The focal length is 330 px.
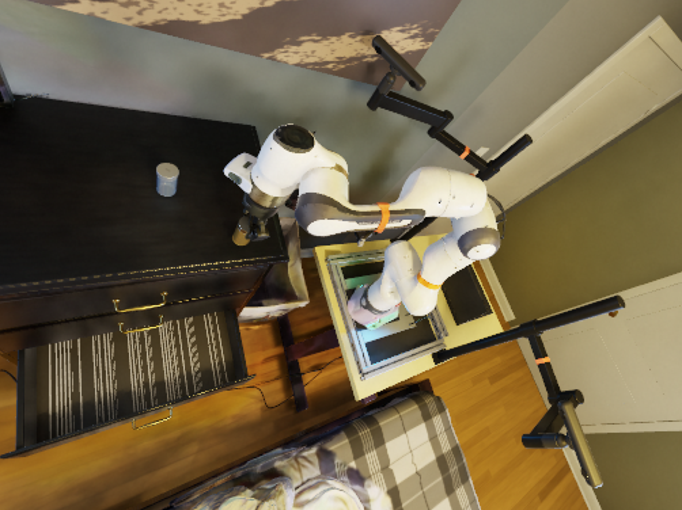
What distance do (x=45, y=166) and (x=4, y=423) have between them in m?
1.277

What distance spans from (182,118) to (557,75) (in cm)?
142.6

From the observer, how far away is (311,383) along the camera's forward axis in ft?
6.814

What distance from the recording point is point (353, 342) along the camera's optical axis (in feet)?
4.165

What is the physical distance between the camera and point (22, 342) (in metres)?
1.038

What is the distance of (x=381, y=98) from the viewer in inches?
35.66

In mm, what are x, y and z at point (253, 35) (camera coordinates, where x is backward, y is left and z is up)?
(-823, 192, 534)

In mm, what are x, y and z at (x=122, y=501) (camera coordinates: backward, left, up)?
(-1624, 837, -995)

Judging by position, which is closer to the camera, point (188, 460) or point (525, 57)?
point (525, 57)

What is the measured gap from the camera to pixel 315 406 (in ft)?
6.669

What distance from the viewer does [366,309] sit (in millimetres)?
1236

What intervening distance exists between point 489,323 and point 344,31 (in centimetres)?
145.2

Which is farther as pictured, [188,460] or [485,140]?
[188,460]

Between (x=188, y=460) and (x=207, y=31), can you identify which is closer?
(x=207, y=31)

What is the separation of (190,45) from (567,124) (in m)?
1.762

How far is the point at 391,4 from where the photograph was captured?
0.794 meters

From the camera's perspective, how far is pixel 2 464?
1562 mm

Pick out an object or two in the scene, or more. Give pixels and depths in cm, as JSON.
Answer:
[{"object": "black furniture", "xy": [50, 331], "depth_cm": 102.0}]
